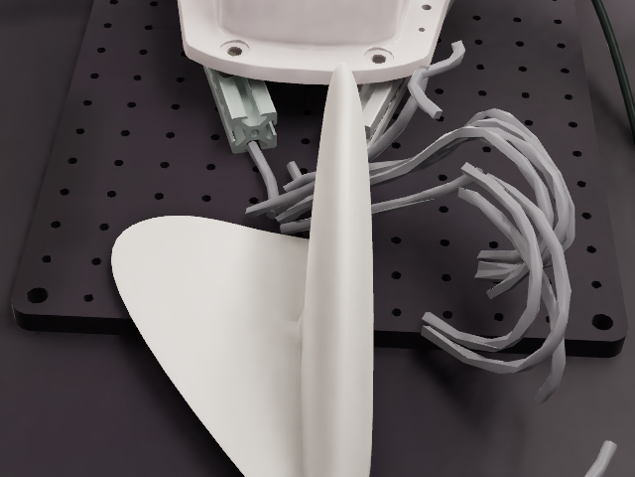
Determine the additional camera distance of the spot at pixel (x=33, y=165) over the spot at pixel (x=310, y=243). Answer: 129 mm.
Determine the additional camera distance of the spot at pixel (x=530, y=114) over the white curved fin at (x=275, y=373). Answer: 153 mm.
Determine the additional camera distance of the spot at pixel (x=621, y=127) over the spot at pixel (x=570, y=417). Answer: 155 mm.
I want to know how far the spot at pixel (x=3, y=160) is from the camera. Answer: 758 mm.
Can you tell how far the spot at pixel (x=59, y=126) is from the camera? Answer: 780 mm.
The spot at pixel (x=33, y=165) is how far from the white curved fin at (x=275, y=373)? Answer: 217 mm.
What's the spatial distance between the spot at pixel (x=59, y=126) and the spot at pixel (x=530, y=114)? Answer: 273 mm.
